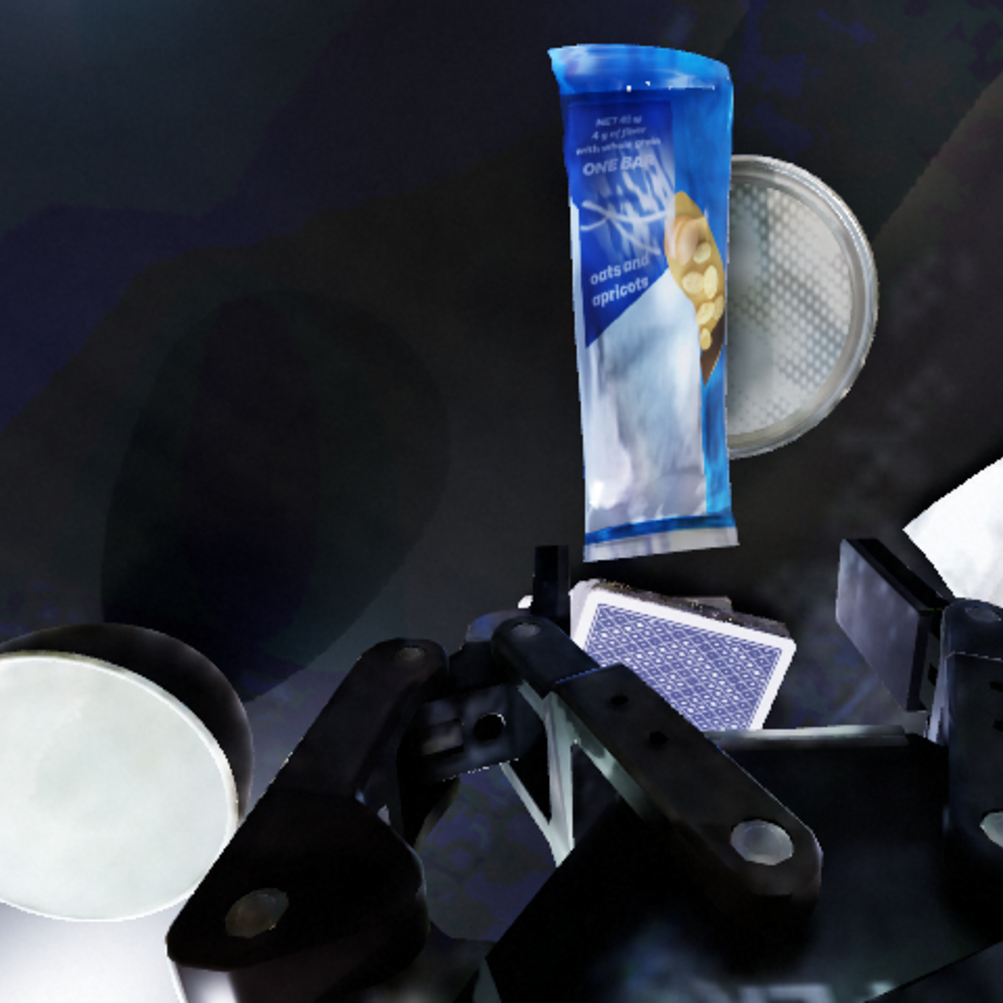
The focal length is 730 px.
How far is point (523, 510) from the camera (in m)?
0.29
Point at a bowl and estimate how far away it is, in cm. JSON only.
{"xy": [132, 772], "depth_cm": 31.0}
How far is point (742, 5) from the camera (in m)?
0.24
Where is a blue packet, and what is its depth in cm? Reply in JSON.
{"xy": [659, 460], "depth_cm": 21.0}
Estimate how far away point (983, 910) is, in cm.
7.1
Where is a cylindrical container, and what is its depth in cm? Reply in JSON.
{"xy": [822, 404], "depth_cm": 22.4}
